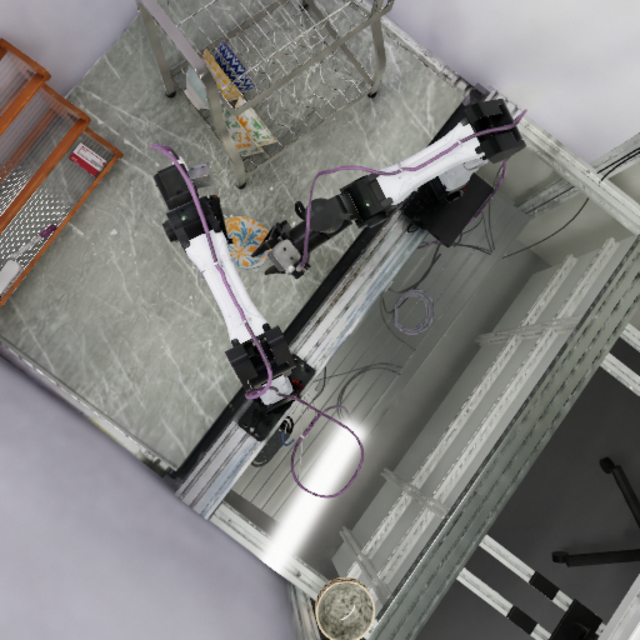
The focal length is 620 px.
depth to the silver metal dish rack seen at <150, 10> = 1.00 m
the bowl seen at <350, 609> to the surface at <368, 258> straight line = 0.77 m
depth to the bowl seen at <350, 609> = 1.32 m
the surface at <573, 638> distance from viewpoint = 1.35 m
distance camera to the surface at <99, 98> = 1.40 m
